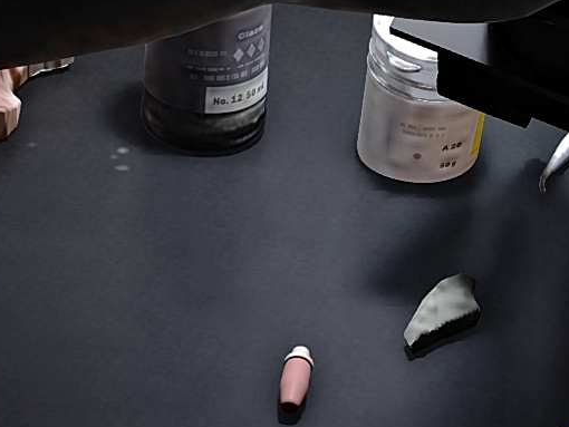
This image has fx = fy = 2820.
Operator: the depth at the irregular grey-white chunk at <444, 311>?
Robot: 92.7 centimeters
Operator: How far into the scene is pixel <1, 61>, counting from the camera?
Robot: 57.0 centimeters
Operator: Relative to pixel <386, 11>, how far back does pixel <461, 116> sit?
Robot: 31.8 centimeters
